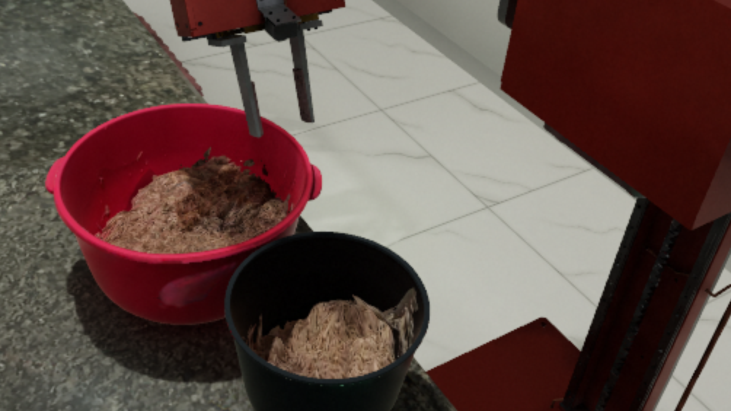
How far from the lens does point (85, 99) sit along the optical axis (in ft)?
4.317

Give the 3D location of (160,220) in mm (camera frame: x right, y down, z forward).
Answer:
(-251, 19, 984)

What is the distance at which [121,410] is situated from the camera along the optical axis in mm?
870

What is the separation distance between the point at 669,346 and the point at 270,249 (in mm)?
715

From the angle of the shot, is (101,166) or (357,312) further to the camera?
(101,166)

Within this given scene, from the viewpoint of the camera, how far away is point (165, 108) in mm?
1038

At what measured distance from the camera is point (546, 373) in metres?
1.640

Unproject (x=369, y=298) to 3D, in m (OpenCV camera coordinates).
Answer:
(0.004, 0.102, 0.893)

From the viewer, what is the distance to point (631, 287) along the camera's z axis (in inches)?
52.12

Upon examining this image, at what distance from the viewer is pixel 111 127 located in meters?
1.003

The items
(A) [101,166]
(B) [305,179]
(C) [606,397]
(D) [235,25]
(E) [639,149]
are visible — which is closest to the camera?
(D) [235,25]

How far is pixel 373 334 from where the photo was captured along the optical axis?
88.9cm

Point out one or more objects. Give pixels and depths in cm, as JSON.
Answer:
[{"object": "red bowl", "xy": [112, 155], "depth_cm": 102.1}, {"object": "black bowl", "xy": [280, 270], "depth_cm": 86.7}]

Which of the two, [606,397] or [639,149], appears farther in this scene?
[606,397]

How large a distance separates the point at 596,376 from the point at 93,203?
93.8 centimetres

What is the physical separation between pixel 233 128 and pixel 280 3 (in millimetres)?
334

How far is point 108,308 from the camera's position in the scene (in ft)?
3.207

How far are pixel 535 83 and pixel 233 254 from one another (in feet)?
1.333
